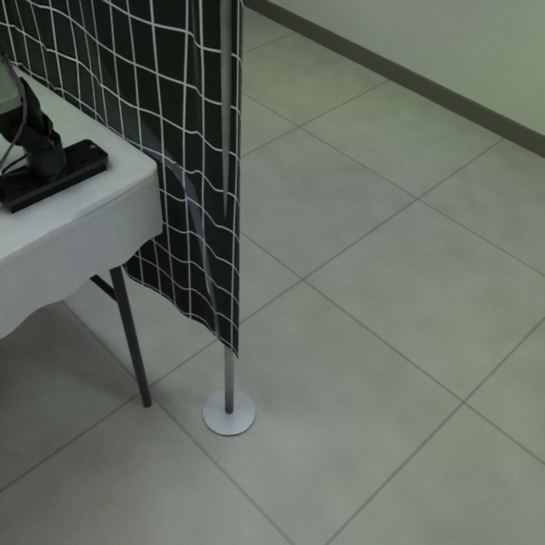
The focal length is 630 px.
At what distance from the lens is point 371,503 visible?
147.2 cm

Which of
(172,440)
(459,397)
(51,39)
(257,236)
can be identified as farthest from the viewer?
(257,236)

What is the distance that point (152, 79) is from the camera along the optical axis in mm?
1042

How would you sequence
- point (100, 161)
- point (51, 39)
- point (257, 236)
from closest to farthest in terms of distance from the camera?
point (100, 161) < point (51, 39) < point (257, 236)

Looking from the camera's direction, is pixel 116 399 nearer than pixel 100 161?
No

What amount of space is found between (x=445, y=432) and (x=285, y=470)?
0.43 meters

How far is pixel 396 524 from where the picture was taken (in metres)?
1.44

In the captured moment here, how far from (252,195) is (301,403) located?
2.827ft

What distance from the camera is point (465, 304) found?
1.92 meters

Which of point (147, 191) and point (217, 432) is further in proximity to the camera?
point (217, 432)

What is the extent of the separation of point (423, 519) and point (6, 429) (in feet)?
3.39

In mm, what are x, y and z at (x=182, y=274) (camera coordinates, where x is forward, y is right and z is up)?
(1353, -194, -5)

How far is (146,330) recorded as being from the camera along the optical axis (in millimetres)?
1792

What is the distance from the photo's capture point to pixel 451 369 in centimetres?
175.1

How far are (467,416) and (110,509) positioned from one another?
922 mm

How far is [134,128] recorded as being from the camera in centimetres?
115.0

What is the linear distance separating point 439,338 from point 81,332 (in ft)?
3.38

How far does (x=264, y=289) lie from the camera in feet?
6.31

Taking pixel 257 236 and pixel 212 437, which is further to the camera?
pixel 257 236

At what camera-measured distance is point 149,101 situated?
1.08 metres

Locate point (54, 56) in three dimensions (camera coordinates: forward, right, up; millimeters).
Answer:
(1234, -430, 425)

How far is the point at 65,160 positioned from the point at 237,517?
2.900ft

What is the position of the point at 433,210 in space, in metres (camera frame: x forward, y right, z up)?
(2.222, 0.572, 0.219)
